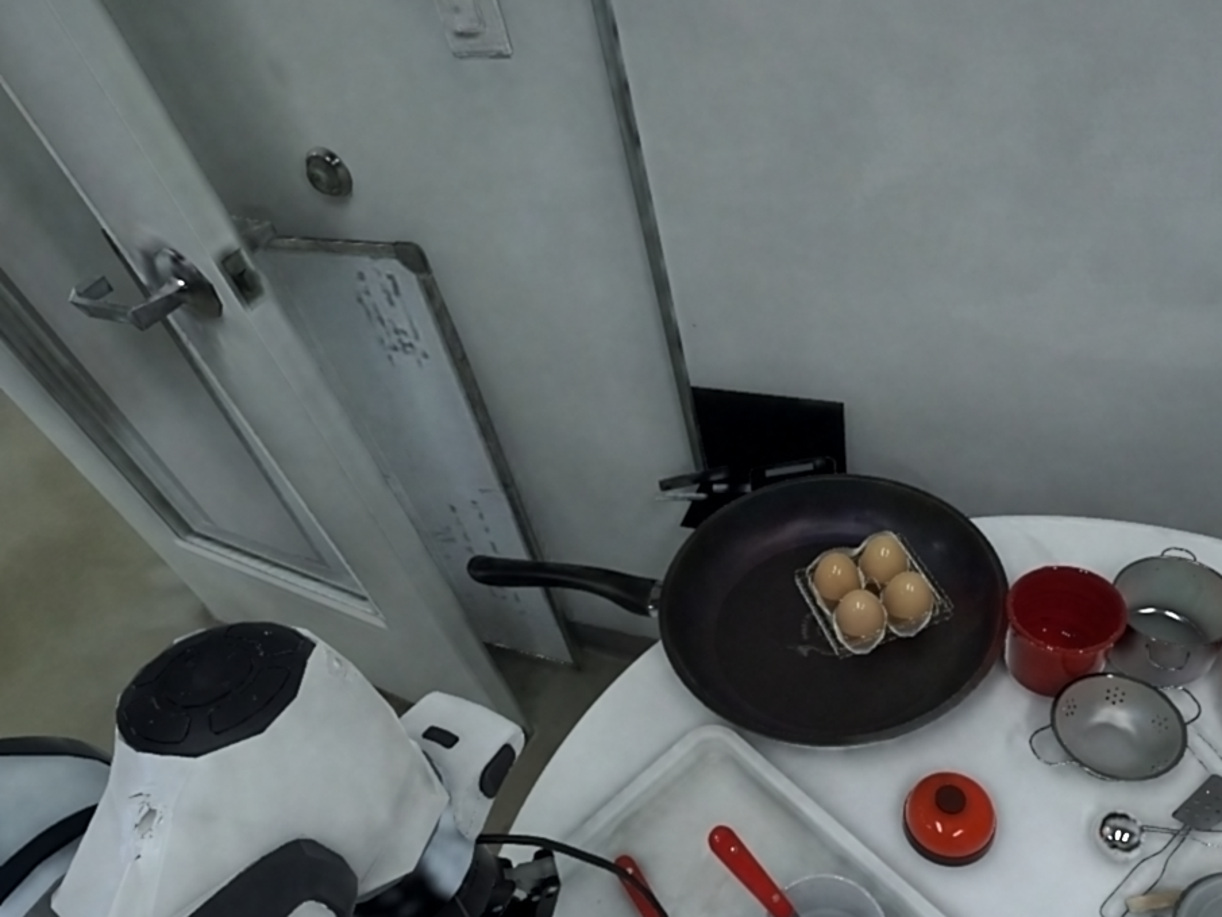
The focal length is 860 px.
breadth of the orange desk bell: 69 mm
